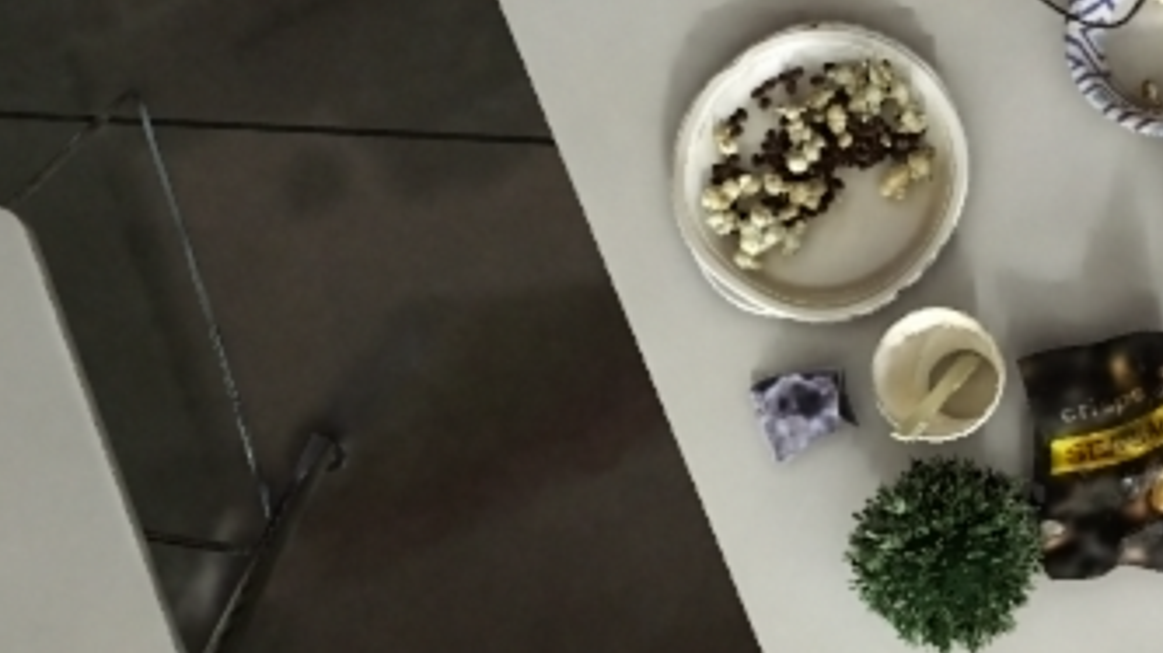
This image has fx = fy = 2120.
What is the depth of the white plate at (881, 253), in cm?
157.6
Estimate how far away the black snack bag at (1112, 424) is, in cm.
147.3
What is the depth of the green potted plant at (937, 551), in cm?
141.7
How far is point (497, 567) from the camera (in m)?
2.369
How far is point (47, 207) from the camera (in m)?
2.572
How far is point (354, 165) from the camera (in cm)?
248.5
